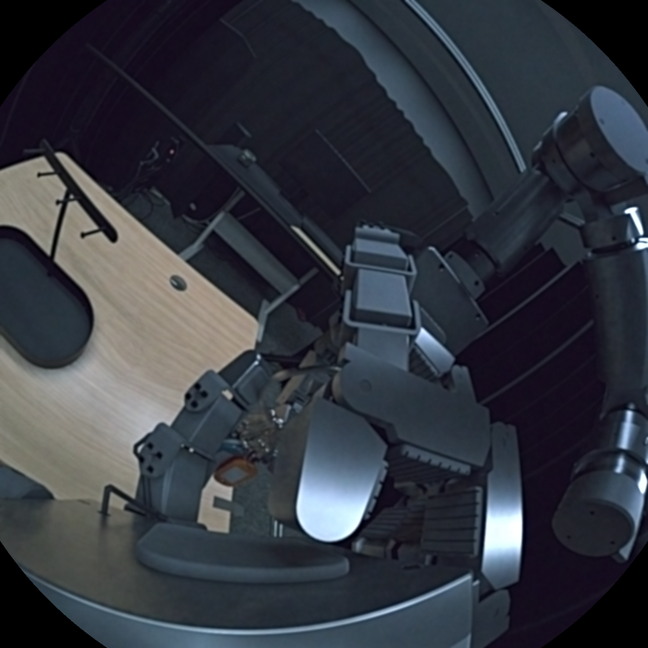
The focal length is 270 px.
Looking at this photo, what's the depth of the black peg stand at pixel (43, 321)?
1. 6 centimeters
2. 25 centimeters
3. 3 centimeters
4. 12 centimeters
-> 2
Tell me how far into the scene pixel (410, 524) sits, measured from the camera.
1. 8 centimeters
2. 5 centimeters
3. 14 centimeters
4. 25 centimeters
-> 1
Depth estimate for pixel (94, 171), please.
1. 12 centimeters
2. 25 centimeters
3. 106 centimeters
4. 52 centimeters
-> 3
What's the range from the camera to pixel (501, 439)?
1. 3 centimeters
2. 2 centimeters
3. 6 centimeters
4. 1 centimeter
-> 3
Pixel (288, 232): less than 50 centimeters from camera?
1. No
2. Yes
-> 1
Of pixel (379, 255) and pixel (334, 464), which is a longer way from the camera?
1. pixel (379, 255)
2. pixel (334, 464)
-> 1
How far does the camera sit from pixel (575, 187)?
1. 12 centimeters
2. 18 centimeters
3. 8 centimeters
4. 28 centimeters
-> 1
